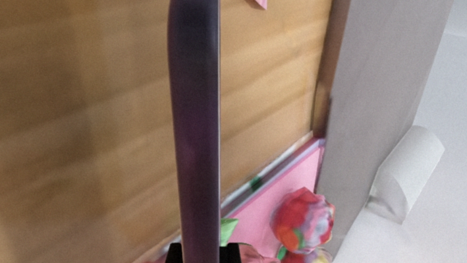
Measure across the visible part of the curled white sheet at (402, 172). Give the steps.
Real size ~ 6.6 cm
Opposite edges: (383, 162), (424, 185)
Size in the image = sqrt((424 - 383)**2 + (185 - 162)**2) = 47 px
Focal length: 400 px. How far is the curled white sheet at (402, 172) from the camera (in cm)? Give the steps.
Distance from the camera = focal length * real size / size in the image = 400 * 6.6 / 47 = 56.2 cm
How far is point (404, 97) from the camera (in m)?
0.551
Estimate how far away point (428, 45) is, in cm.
54.8
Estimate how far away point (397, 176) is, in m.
0.548
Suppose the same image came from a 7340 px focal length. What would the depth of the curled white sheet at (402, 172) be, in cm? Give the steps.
Distance from the camera = focal length * real size / size in the image = 7340 * 6.6 / 47 = 1030.7 cm
